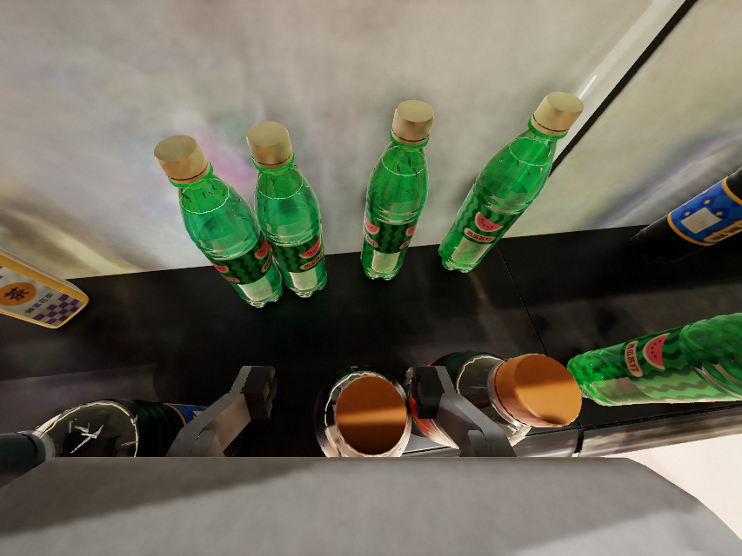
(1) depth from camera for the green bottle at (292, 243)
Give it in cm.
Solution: 26.2 centimeters
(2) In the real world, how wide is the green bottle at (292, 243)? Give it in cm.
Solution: 5.9 centimeters
